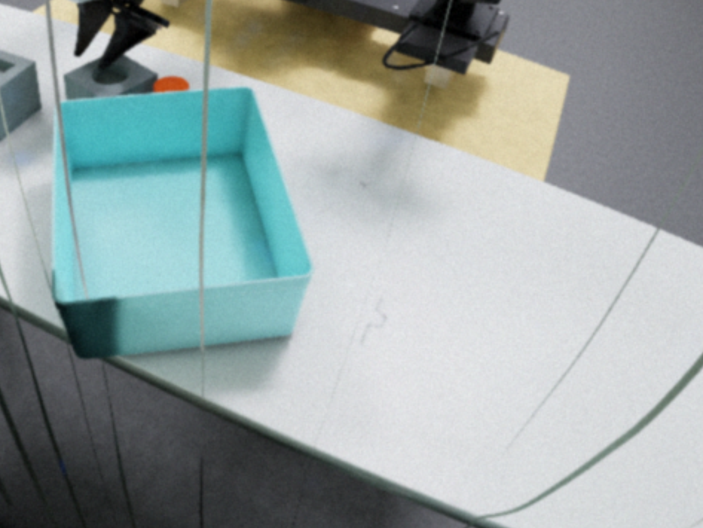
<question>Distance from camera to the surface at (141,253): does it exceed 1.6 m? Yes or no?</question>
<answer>no</answer>
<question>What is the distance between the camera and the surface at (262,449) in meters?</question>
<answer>approximately 1.483 m</answer>
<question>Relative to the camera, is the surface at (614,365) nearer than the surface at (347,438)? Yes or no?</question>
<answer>no</answer>
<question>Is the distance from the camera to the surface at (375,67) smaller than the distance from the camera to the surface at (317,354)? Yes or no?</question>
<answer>no</answer>
